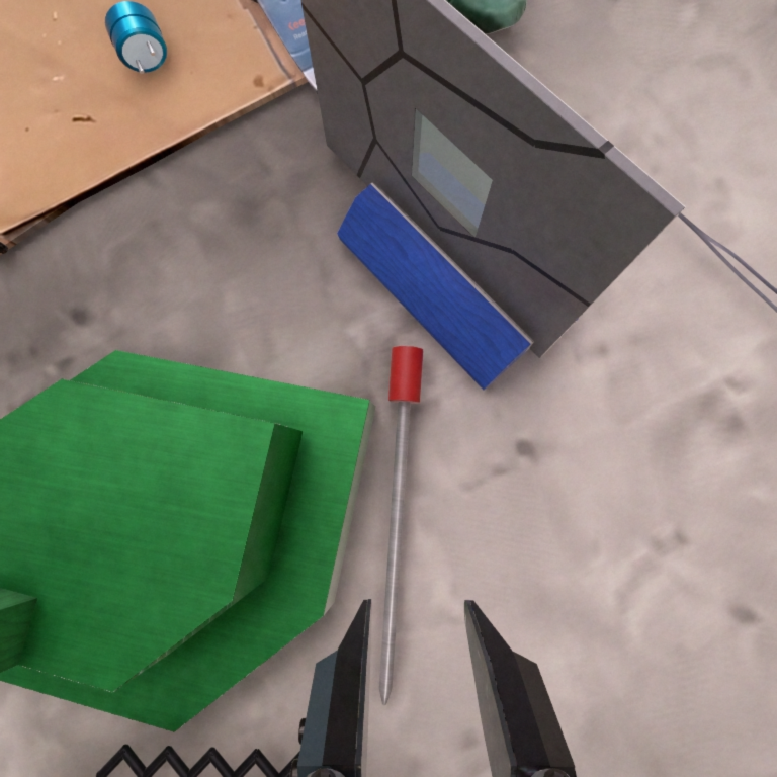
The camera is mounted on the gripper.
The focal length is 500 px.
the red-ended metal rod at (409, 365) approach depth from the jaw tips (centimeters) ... 10
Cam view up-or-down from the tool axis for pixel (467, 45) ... up
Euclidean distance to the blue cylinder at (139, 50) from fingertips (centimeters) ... 31
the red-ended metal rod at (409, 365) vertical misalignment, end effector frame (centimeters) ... up by 6
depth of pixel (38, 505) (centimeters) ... 19
